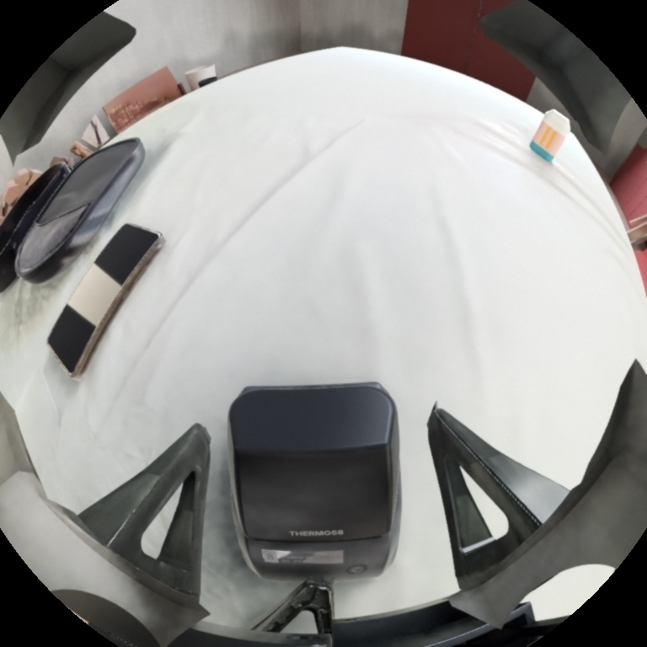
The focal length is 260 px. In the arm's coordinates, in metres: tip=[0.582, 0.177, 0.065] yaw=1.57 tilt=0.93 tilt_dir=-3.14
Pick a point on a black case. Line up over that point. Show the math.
Black case: pixel (37, 251)
Going straight down, the gripper lands at: (318, 431)
Error right in the picture ≈ -0.372 m
Error up in the picture ≈ 0.183 m
Picture right, in the arm's axes = (cos(yaw), sin(yaw)) = (cos(1.57), sin(1.57)) = (0.001, 1.000)
Picture up, in the arm's axes = (-sin(yaw), cos(yaw)) = (-1.000, 0.001)
Move = error right · picture right + error up · picture up = -0.372 · (0.001, 1.000) + 0.183 · (-1.000, 0.001) = (-0.183, -0.372) m
New position = tip + move = (0.582, 0.177) + (-0.183, -0.372) = (0.399, -0.195) m
Distance to move = √((-0.183)² + (-0.372)²) = 0.415 m
Already lined up (within 0.02 m)? 0.415 ≥ 0.02, so no
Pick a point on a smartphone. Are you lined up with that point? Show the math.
Smartphone: pixel (94, 314)
Going straight down, the gripper lands at: (318, 431)
Error right in the picture ≈ -0.207 m
Error up in the picture ≈ 0.090 m
Picture right, in the arm's axes = (cos(yaw), sin(yaw)) = (cos(1.57), sin(1.57)) = (0.001, 1.000)
Picture up, in the arm's axes = (-sin(yaw), cos(yaw)) = (-1.000, 0.001)
Move = error right · picture right + error up · picture up = -0.207 · (0.001, 1.000) + 0.090 · (-1.000, 0.001) = (-0.090, -0.207) m
New position = tip + move = (0.582, 0.177) + (-0.090, -0.207) = (0.492, -0.030) m
Distance to move = √((-0.090)² + (-0.207)²) = 0.226 m
Lined up (within 0.02 m)? 0.226 ≥ 0.02, so no
